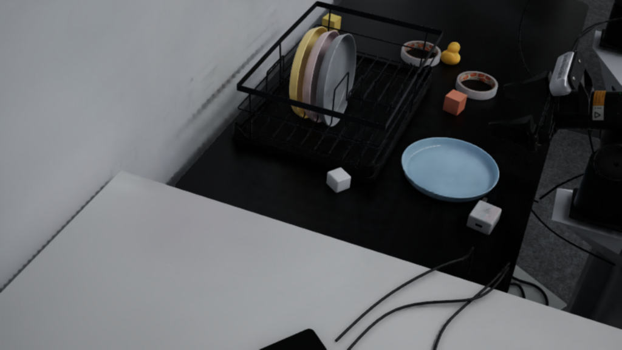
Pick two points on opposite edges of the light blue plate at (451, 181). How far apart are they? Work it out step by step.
True span ~ 18.3 cm
Edge pixels: (401, 157), (497, 181)
Span in the image = sqrt((497 - 401)**2 + (181 - 157)**2) = 99 px
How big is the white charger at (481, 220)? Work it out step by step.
True span ~ 5.7 cm
Edge pixels: (475, 230), (492, 204)
Span in the image = sqrt((492 - 475)**2 + (230 - 204)**2) = 31 px
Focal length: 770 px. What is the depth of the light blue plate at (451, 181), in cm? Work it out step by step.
Depth = focal length * true span / span in the image = 770 * 18.3 / 99 = 142.3 cm
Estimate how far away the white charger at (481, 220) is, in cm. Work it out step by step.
Depth = focal length * true span / span in the image = 770 * 5.7 / 31 = 141.6 cm
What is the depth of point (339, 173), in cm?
139.9
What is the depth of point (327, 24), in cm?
185.7
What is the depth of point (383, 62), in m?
1.742
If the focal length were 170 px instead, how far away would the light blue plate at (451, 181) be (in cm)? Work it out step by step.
Depth = focal length * true span / span in the image = 170 * 18.3 / 99 = 31.4 cm
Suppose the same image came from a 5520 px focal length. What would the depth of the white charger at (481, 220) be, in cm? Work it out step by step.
Depth = focal length * true span / span in the image = 5520 * 5.7 / 31 = 1015.0 cm
